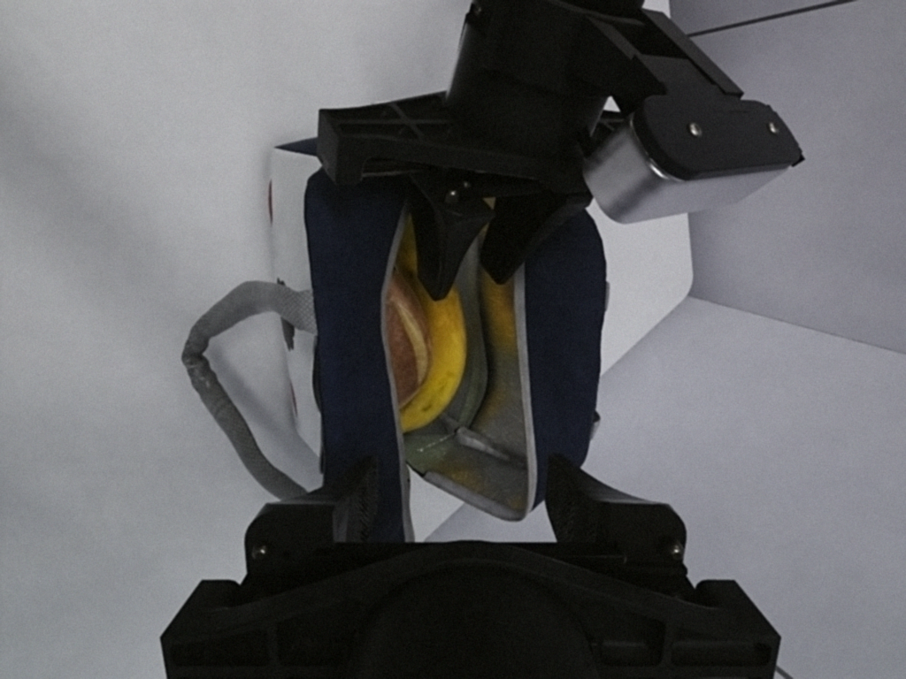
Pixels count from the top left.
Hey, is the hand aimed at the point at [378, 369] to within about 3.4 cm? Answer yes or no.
no
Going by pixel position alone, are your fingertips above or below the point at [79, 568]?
above
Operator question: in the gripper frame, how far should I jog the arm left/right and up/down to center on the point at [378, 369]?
left 4.2 cm, up 3.5 cm
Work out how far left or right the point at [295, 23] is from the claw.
left 11.4 cm
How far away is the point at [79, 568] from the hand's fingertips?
35.0 cm
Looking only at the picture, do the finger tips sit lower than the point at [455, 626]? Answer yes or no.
no
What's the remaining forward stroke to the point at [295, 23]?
18.0 cm
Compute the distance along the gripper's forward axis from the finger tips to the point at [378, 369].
4.6 cm
